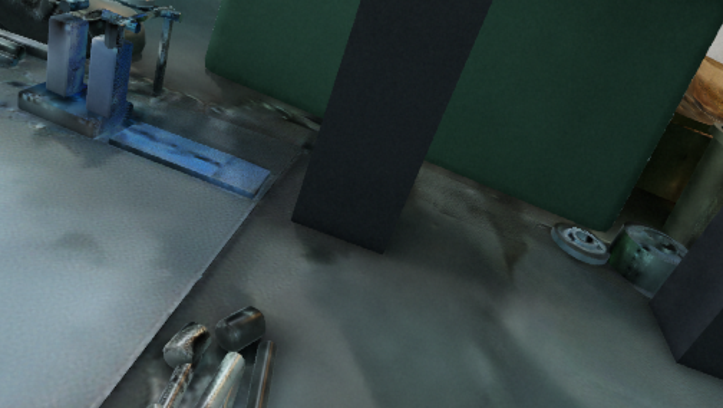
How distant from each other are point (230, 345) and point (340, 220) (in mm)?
271

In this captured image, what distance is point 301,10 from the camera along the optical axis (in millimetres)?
1058

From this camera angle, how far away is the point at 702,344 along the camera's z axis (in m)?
0.797

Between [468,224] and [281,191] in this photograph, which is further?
[468,224]

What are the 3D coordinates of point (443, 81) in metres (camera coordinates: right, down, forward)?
(0.100, -0.148, 0.677)

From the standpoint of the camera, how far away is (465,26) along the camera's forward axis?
2.113 ft

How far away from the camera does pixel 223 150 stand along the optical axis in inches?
35.72

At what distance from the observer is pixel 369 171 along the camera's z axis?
750 millimetres

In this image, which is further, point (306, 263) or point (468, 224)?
point (468, 224)

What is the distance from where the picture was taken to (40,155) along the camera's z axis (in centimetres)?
74.8

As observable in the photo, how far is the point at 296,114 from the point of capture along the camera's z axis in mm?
1122

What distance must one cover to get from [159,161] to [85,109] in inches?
5.14

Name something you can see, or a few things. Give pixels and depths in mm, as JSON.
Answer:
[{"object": "small grey metal disc", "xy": [574, 233], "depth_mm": 1031}, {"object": "flat blue bar", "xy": [155, 144], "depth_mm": 838}]

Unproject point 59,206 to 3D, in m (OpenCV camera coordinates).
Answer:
(-0.357, 0.002, 0.681)

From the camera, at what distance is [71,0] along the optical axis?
772 millimetres

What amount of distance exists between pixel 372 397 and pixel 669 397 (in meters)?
0.434

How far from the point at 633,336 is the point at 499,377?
29.3 centimetres

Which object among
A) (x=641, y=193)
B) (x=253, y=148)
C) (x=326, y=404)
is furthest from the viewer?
(x=641, y=193)
